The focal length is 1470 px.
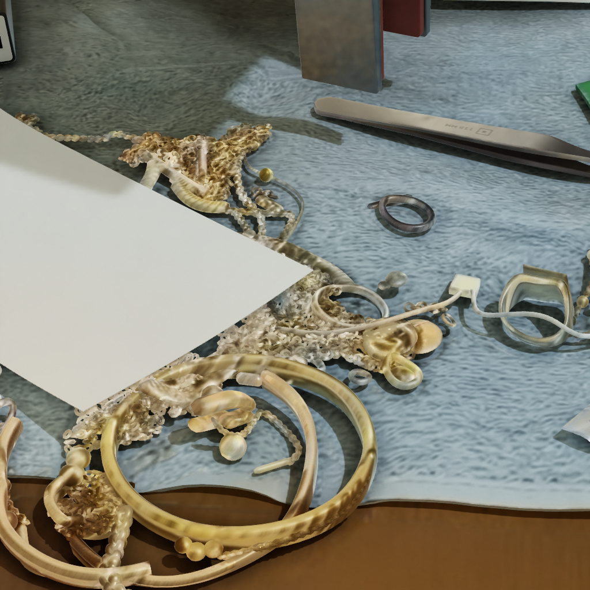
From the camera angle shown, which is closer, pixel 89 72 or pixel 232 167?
pixel 232 167

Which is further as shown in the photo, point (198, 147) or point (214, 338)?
point (198, 147)

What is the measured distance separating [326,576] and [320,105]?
182mm

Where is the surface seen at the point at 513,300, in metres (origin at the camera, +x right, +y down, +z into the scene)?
(0.057, 0.001, 0.381)

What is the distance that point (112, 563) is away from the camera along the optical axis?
1.055 ft

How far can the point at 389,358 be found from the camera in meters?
0.36

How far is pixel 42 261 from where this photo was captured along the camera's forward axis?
15.78 inches

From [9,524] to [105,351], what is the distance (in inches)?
2.12

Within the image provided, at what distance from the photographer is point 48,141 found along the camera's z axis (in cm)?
44.6

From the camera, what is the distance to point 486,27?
19.50 inches

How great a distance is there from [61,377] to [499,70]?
0.631 ft

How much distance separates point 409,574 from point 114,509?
0.07m

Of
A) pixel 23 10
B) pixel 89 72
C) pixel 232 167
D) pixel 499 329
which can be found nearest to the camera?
pixel 499 329

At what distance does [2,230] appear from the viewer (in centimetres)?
41.4

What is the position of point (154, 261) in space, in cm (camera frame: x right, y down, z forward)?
(-3.8, -0.9, 39.5)

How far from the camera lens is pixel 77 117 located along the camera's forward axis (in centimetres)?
46.9

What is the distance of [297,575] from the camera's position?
0.33 m
